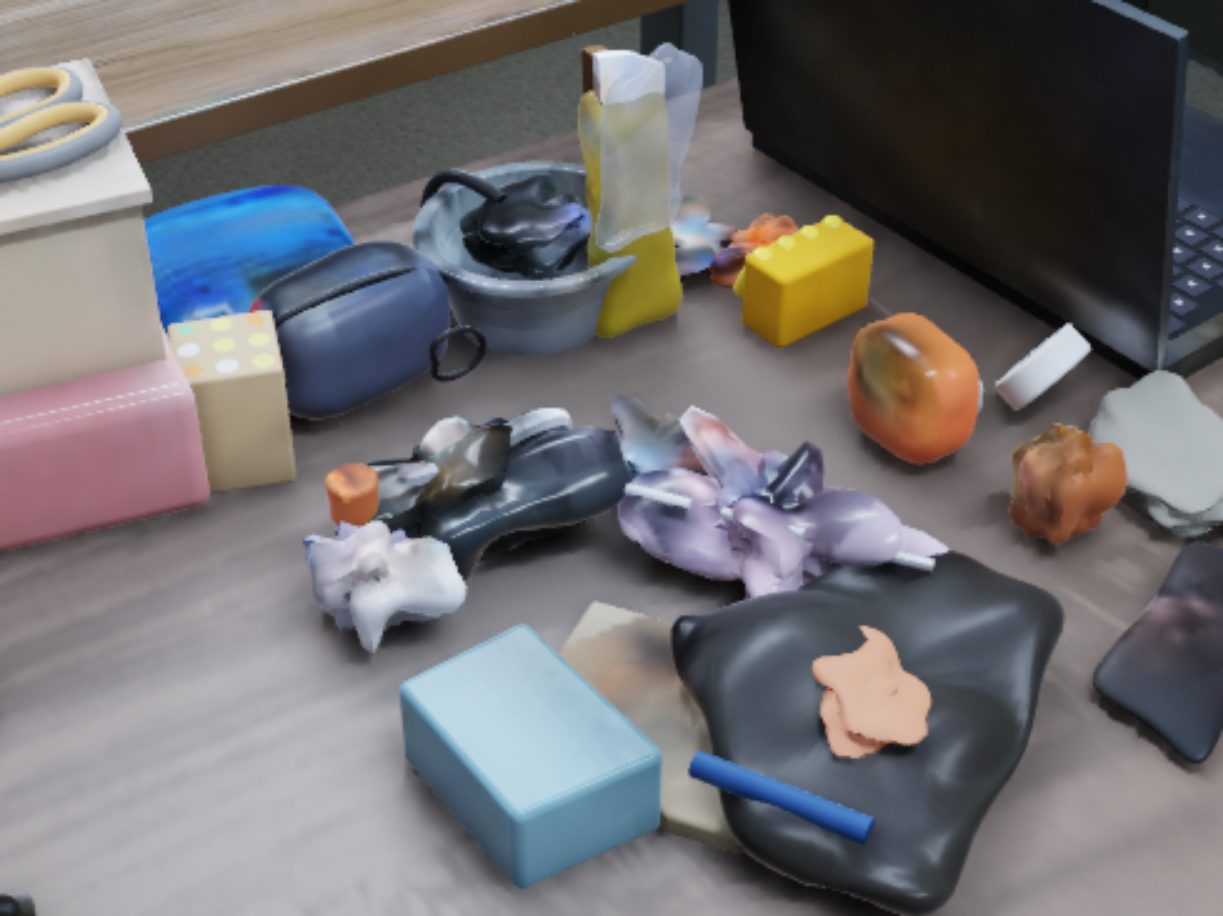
Give me the range from the camera to the black bag. Use millimeters. 857 mm
Give me the range from the camera to the translucent packet at (651, 141). Use millimeters. 1004 mm
Give me the range from the camera to the purple foil at (751, 476). Use millimeters. 994 mm
Give me the range from the camera to the black laptop. Use millimeters. 1035 mm
How wide is the black bag in millimeters? 158 mm
